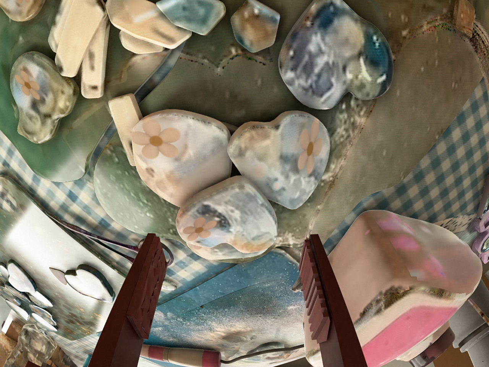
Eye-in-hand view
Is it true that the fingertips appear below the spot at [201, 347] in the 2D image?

no

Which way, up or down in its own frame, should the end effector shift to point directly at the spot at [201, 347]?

down

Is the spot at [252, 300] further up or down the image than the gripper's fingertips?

down

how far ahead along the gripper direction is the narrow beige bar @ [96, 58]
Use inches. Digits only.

1.0

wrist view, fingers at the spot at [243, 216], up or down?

up

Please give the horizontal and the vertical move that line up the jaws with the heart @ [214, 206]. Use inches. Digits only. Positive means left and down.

0.3, -0.8

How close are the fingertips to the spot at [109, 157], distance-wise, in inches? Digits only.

3.3

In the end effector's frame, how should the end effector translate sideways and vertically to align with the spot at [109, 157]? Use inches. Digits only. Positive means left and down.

2.7, -1.4

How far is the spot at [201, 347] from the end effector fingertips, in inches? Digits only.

8.6

